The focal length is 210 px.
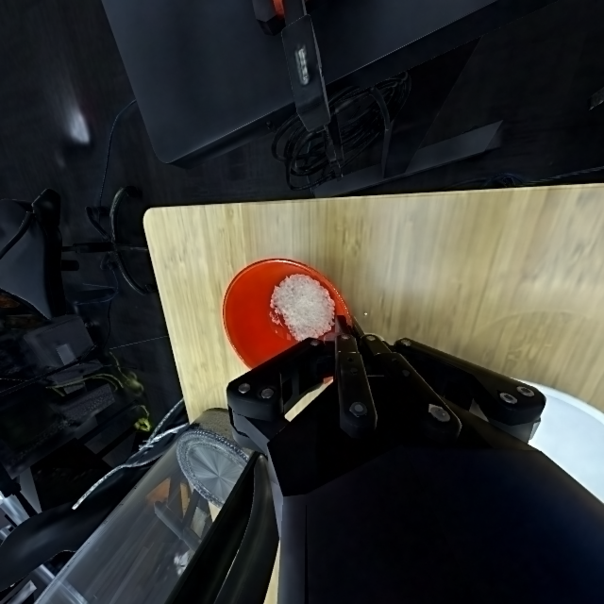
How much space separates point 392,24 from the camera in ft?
0.429

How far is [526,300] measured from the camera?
15.0cm

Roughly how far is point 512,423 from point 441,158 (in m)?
0.896

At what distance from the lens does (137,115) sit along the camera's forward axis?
107.5cm

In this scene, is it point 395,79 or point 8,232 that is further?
point 8,232

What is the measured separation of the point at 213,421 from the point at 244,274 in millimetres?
231

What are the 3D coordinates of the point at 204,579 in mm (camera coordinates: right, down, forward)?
(-80, 227, 170)

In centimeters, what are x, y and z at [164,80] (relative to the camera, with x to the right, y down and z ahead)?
(-12.2, -19.6, 18.4)

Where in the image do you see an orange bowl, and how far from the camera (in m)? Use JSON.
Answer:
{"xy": [262, 278], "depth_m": 0.185}

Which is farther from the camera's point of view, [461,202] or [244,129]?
[244,129]

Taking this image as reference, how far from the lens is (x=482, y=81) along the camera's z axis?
2.127ft

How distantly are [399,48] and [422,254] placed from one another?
0.133 m

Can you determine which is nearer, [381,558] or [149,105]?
[381,558]

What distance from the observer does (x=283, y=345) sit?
0.694ft

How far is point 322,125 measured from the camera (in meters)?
0.141

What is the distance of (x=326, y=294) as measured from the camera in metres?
0.177

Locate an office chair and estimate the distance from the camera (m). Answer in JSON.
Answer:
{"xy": [32, 237], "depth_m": 0.830}

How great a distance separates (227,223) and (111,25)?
19.0 centimetres

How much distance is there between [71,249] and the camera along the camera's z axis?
3.451 ft
